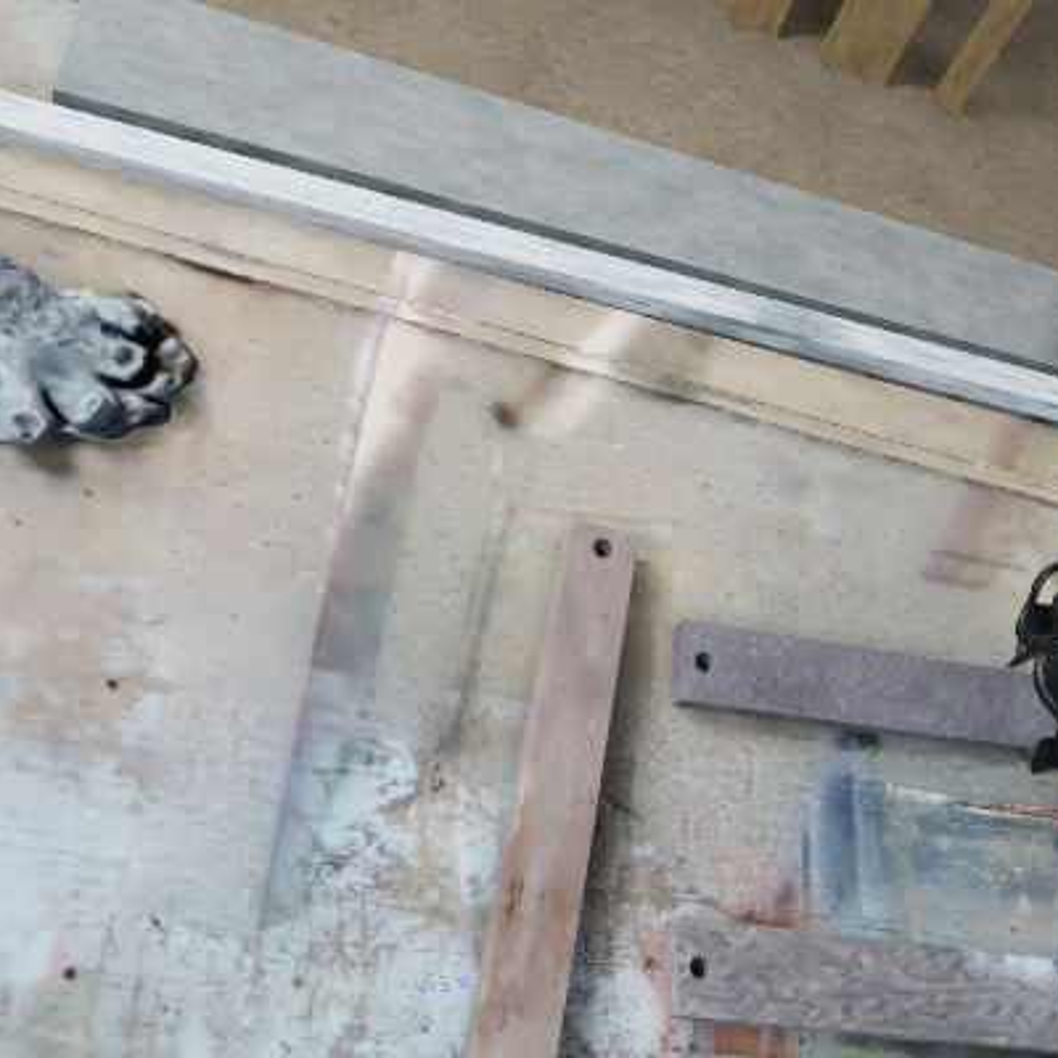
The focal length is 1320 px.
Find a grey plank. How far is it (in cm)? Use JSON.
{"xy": [784, 673], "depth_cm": 109.3}
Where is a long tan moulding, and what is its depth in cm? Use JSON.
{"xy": [567, 318], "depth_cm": 117.1}
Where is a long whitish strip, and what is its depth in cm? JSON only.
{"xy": [577, 271], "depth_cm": 117.2}
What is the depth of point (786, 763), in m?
1.083
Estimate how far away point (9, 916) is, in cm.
83.5
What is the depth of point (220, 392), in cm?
103.1
